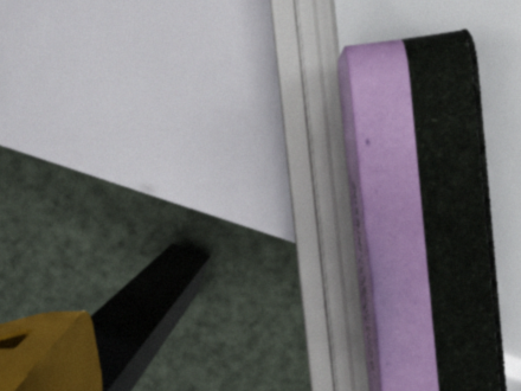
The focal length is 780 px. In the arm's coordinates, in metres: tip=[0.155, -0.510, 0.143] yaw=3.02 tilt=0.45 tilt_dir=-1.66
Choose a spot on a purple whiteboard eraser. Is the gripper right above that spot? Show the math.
Purple whiteboard eraser: pixel (393, 198)
Spot straight below the gripper: (345, 215)
Gap right in the picture ≈ 0.009 m
Gap up in the picture ≈ 0.009 m
Picture right, in the arm's axes = (cos(yaw), sin(yaw)) = (cos(3.02), sin(3.02)) = (-0.993, 0.121)
Picture up, in the arm's axes = (-sin(yaw), cos(yaw)) = (-0.121, -0.993)
Move = gap right × picture right + gap up × picture up = 0.009 × (-0.993, 0.121) + 0.009 × (-0.121, -0.993) = (-0.010, -0.008) m
New position = tip + move = (0.155, -0.510) + (-0.010, -0.008) = (0.145, -0.518) m
Distance to move = √((-0.010)² + (-0.008)²) = 0.013 m
Lined up (within 0.02 m)? 0.013 < 0.02, so yes
